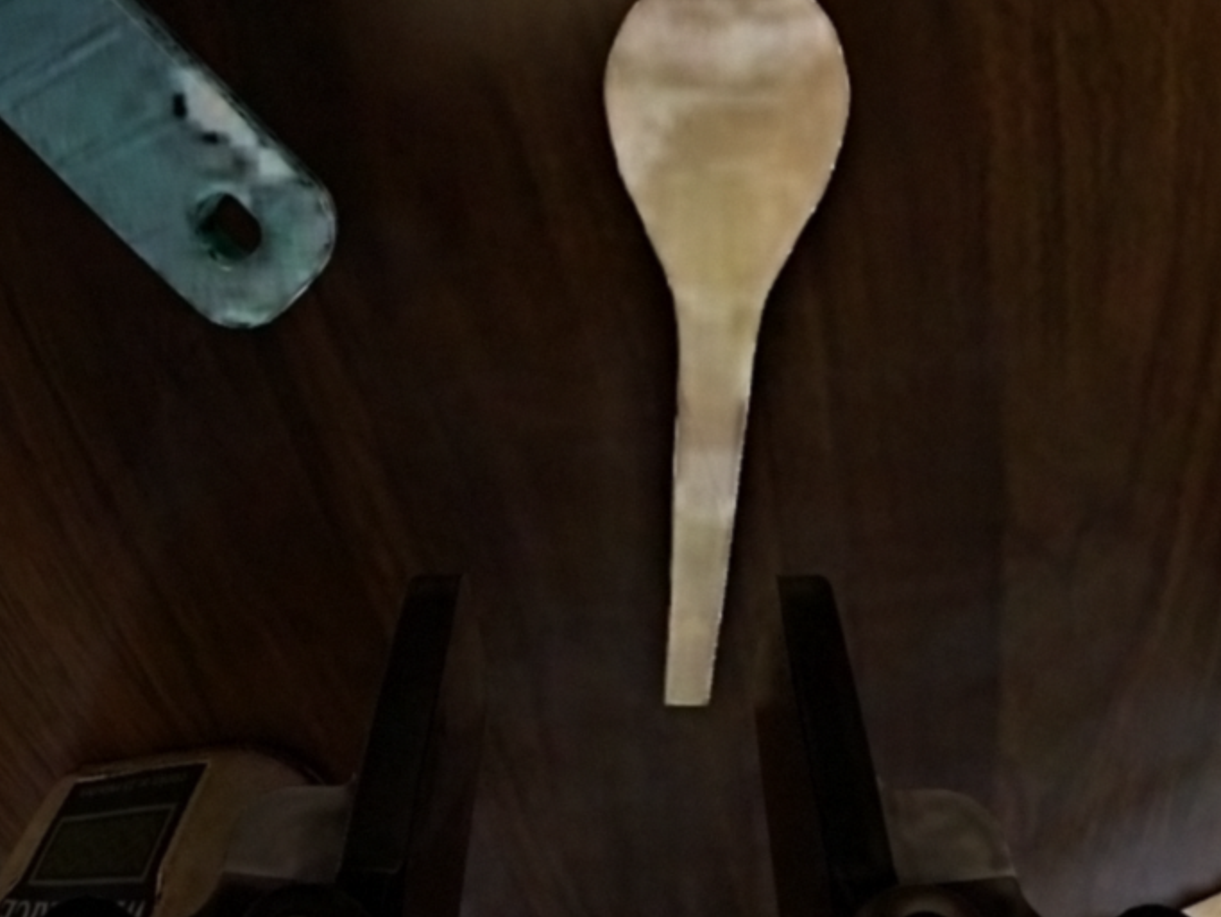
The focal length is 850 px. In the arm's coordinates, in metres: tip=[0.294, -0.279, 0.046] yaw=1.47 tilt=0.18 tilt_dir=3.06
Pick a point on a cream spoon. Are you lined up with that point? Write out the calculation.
Cream spoon: pixel (749, 102)
Spot straight below the gripper: (626, 408)
Offset right in the image ~ 0.020 m
Offset up in the image ~ 0.055 m
Image right, in the arm's axes = (cos(yaw), sin(yaw)) = (cos(1.47), sin(1.47)) = (0.101, 0.995)
Image up, in the arm's axes = (-sin(yaw), cos(yaw)) = (-0.995, 0.101)
Move = offset right * image right + offset up * image up = 0.020 * (0.101, 0.995) + 0.055 * (-0.995, 0.101) = (-0.053, 0.025) m
Goal = tip + move = (0.294, -0.279) + (-0.053, 0.025) = (0.241, -0.254) m
Length of the move = sqrt((-0.053)**2 + 0.025**2) = 0.059 m
Lined up (within 0.02 m)? 0.059 >= 0.02, so no
